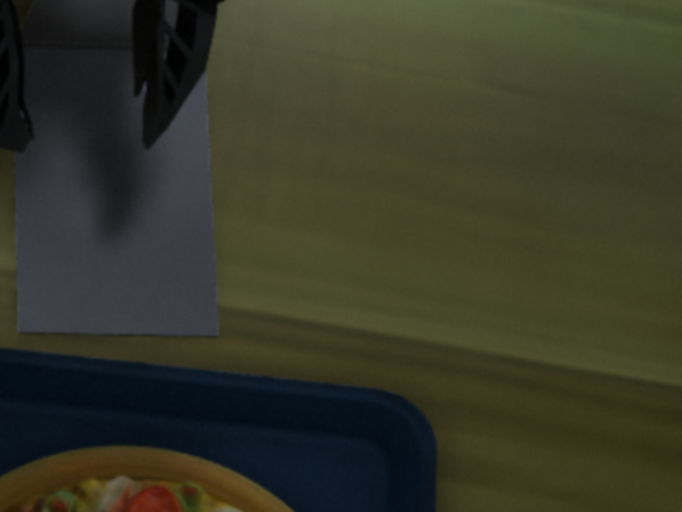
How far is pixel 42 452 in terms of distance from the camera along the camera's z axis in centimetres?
142.0

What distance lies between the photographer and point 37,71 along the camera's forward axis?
1508mm

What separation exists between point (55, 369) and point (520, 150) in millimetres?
219

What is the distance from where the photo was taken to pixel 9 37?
135.2cm

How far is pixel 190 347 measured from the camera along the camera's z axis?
4.777ft

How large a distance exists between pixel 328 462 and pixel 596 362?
0.117 m

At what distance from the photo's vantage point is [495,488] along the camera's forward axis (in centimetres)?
144.4

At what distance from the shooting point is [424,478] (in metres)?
1.422

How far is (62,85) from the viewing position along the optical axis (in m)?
1.507

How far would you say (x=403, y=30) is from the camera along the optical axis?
1.546 metres

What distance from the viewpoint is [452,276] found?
1.489m

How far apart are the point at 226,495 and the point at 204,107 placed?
18.0cm

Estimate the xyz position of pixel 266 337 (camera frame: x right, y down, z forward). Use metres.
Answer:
(-0.029, 0.031, 1.463)

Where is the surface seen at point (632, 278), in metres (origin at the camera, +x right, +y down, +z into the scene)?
(0.114, 0.009, 1.500)

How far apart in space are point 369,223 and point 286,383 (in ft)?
0.301

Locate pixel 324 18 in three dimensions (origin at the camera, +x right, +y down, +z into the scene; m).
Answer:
(-0.007, -0.095, 1.543)
